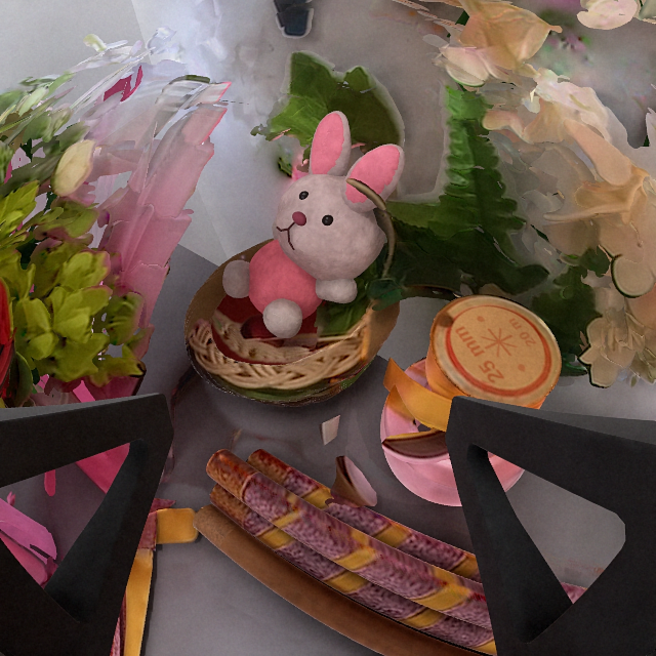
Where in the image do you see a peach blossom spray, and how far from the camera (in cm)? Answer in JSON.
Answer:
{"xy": [418, 254], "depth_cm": 19.2}

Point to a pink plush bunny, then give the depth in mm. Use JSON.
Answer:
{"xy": [308, 257], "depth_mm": 169}

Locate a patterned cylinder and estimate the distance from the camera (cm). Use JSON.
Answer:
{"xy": [314, 524], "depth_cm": 12.5}

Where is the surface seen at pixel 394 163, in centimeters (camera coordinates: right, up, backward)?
(3.2, 8.0, -14.2)

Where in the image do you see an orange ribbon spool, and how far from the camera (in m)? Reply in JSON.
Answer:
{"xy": [522, 352], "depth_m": 0.124}

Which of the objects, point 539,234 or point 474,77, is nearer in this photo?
point 474,77

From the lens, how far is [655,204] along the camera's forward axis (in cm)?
8.1

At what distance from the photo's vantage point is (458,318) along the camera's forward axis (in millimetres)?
140

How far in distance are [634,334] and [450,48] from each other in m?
0.160

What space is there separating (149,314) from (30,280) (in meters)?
0.055

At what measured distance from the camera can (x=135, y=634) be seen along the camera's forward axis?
0.340 ft

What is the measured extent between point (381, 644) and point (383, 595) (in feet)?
0.082

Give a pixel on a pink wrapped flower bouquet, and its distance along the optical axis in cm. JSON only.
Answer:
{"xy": [131, 247], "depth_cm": 12.8}

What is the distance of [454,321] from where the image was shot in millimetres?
139

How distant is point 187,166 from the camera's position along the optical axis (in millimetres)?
116

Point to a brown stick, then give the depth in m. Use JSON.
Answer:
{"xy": [347, 611], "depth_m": 0.106}

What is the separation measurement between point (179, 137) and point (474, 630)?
25.6 cm

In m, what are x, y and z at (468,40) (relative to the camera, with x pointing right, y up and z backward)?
(0.058, 0.119, -0.089)

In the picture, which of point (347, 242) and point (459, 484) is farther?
point (347, 242)

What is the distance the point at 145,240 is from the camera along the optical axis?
0.127 meters

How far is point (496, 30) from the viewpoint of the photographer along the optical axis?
0.079 m

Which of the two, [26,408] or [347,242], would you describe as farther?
[347,242]

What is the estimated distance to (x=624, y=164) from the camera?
0.253 ft
